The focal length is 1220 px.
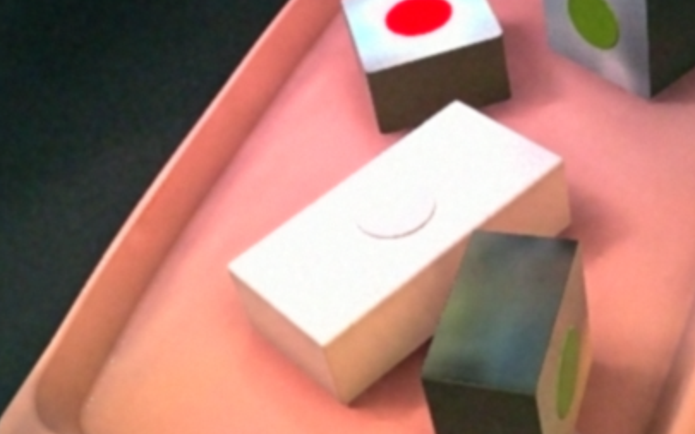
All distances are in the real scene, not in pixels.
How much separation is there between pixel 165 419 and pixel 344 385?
0.04 m

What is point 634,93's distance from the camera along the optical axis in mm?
319

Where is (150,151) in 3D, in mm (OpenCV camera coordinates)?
(-57, -19, 349)

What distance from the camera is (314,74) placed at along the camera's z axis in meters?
0.35

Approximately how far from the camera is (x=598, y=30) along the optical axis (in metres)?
0.32

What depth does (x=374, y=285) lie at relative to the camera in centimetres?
25.9

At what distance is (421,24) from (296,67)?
0.163ft

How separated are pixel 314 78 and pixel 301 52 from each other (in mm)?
12

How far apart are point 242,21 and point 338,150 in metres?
0.08

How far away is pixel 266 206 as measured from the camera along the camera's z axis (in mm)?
318

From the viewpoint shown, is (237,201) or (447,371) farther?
(237,201)

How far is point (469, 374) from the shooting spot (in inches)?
8.53

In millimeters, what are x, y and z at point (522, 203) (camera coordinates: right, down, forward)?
(39, -3, 272)

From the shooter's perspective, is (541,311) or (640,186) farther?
(640,186)

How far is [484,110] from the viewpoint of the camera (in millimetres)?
327

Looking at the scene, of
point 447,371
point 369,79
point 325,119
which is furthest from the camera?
point 325,119

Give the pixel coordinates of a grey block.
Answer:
(524, 289)

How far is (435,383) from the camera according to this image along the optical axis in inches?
8.64
